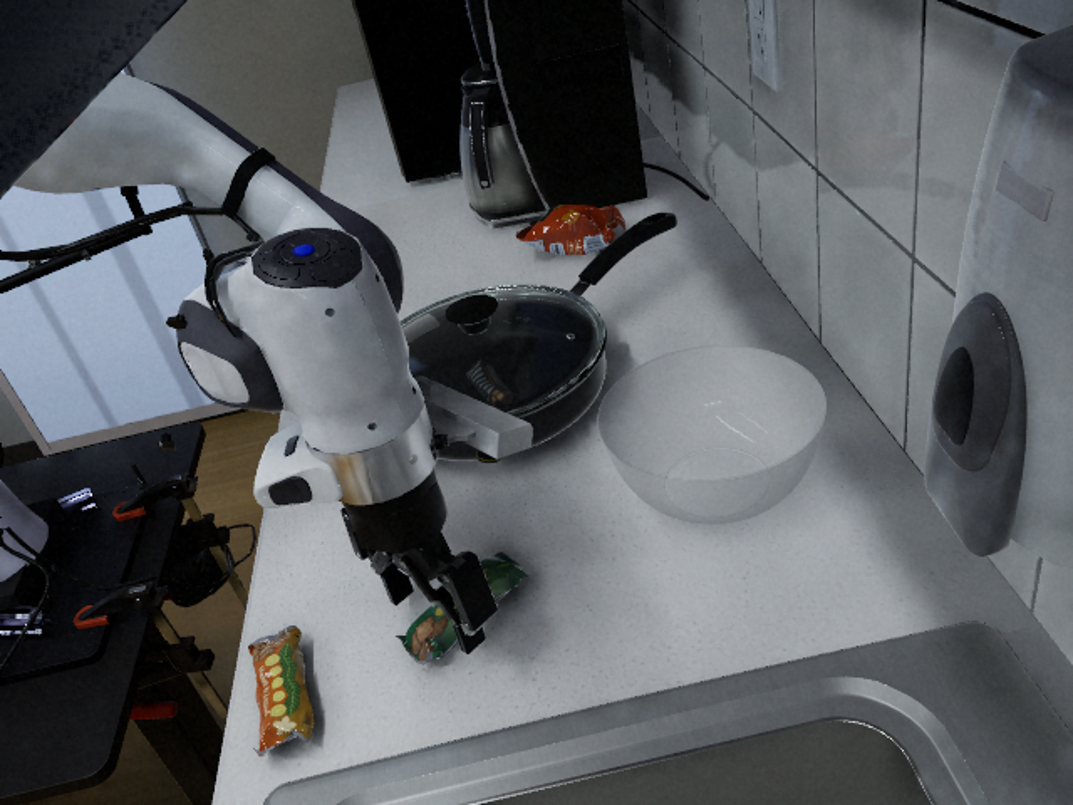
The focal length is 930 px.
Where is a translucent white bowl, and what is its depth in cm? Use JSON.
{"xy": [718, 401], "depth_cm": 92.3}
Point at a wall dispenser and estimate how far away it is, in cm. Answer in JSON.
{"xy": [976, 451], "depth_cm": 46.4}
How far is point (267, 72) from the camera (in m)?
2.296
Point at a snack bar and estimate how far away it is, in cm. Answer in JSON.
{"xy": [277, 659], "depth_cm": 76.4}
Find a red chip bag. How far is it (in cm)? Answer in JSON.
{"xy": [560, 225], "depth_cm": 128.8}
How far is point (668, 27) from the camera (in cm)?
138.9
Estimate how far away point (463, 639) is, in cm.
72.6
